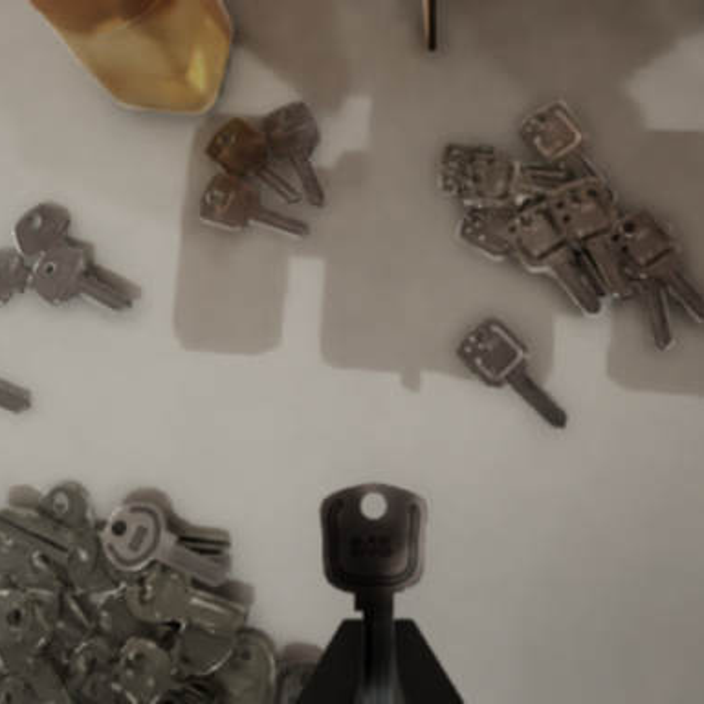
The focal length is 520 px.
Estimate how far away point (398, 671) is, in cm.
8.7
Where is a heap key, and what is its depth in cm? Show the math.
Location: (74, 519)
Edge pixels: (60, 527), (78, 489)
Size in the image = √((78 - 60)² + (527 - 489)²) = 42 px
Real size ≈ 1.5 cm
Distance = focal length · real size / size in the image = 520 · 1.5 / 42 = 18.6 cm
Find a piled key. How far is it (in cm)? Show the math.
Location: (527, 246)
Edge pixels: (518, 215), (588, 316)
Size in the image = √((588 - 518)² + (316 - 215)²) = 123 px
Real size ≈ 4.4 cm
Distance = focal length · real size / size in the image = 520 · 4.4 / 123 = 18.6 cm
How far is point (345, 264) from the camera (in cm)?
20.0
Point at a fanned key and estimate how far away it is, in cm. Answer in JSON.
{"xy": [248, 149], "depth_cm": 21.1}
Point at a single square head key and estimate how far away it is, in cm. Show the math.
Location: (481, 358)
Edge pixels: (470, 330), (567, 427)
Size in the image = √((567 - 470)² + (427 - 330)²) = 137 px
Real size ≈ 4.7 cm
Distance = focal length · real size / size in the image = 520 · 4.7 / 137 = 17.8 cm
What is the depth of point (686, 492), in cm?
17.3
